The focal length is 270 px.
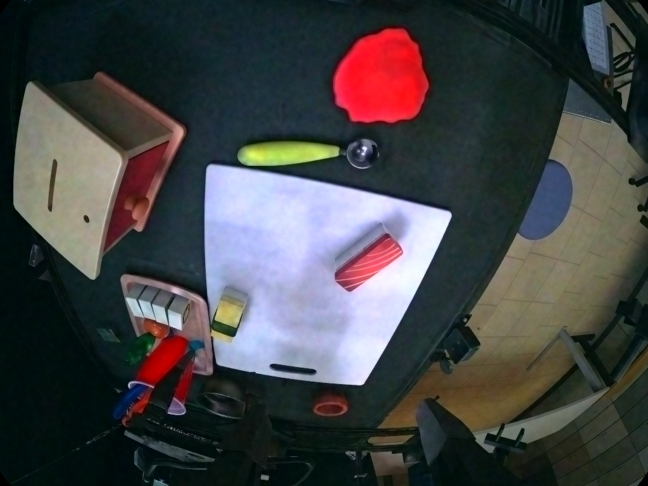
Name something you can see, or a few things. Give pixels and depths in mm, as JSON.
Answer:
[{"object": "melon baller", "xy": [369, 150], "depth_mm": 255}, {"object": "toy salmon slice", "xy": [361, 267], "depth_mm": 279}, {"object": "small reddish-brown bowl", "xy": [338, 403], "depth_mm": 448}, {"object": "white cutting board", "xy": [316, 319], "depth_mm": 367}, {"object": "red modelling dough", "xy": [393, 73], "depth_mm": 210}, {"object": "wooden box", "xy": [72, 199], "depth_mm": 162}]

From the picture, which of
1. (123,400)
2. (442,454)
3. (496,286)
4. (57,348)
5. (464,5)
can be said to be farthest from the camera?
(496,286)

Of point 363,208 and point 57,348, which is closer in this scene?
point 363,208

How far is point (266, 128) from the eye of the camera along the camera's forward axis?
24.6cm

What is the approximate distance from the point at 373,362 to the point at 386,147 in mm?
339

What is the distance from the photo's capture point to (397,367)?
447 millimetres

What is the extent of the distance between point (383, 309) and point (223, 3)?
40.6 cm

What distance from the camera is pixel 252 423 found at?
9.1cm

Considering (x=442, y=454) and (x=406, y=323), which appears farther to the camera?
(x=406, y=323)

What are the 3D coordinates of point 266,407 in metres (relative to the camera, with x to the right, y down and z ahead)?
(-0.131, 0.376, 0.536)

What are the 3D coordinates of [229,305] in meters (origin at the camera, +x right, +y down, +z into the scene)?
(-0.114, 0.075, 0.311)

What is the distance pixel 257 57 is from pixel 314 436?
2.775 feet

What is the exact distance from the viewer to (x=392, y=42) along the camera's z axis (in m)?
0.194

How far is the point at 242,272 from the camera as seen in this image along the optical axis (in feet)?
1.067

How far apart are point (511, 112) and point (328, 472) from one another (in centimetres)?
94.6

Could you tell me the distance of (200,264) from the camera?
1.078 feet

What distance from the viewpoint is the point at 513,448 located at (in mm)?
352

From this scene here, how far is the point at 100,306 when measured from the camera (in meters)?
0.382
